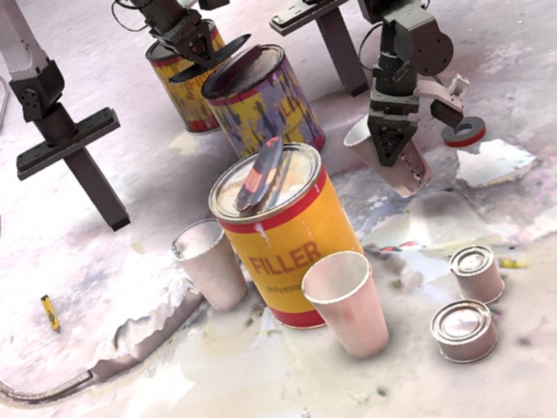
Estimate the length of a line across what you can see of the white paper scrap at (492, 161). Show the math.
Actual size ≈ 10.9 cm
Opposite edges: (459, 169), (530, 153)
Apparent size = sqrt((530 - 459)^2 + (169 - 153)^2) = 73 px
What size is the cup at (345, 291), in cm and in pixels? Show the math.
Actual size ≈ 13.5 cm
Opposite edges: (321, 259), (386, 343)
Apparent size = sqrt((386 - 321)^2 + (343 - 259)^2) = 106 px
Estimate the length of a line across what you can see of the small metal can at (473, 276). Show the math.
Actual size ≈ 5.3 cm
Opposite edges: (456, 283), (497, 268)
Apparent size = sqrt((497 - 456)^2 + (283 - 268)^2) = 44 px
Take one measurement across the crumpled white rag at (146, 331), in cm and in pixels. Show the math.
Actual size ≈ 5.5 cm
Opposite edges: (135, 319), (159, 346)
Apparent size = sqrt((159 - 135)^2 + (346 - 319)^2) = 36 px
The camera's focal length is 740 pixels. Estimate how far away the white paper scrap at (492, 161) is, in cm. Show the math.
Distance = focal length * actual size / apparent size = 740 * 10.9 / 73 = 110.5 cm
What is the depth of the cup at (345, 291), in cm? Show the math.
Distance = focal length * actual size / apparent size = 740 * 13.5 / 106 = 94.2 cm
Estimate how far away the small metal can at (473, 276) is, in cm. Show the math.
Distance = focal length * actual size / apparent size = 740 * 5.3 / 44 = 89.1 cm
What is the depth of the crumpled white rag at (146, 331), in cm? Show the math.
Distance = focal length * actual size / apparent size = 740 * 5.5 / 36 = 113.1 cm
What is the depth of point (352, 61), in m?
1.50
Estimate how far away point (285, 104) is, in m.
1.33
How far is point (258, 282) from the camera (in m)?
1.02
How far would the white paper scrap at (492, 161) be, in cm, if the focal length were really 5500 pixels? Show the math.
Distance = focal length * actual size / apparent size = 5500 * 10.9 / 73 = 821.2 cm
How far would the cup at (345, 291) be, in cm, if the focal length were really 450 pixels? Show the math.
Distance = focal length * actual size / apparent size = 450 * 13.5 / 106 = 57.3 cm
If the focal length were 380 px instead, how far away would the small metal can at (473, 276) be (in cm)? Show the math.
Distance = focal length * actual size / apparent size = 380 * 5.3 / 44 = 45.8 cm
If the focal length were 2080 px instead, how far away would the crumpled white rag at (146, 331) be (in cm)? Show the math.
Distance = focal length * actual size / apparent size = 2080 * 5.5 / 36 = 317.8 cm
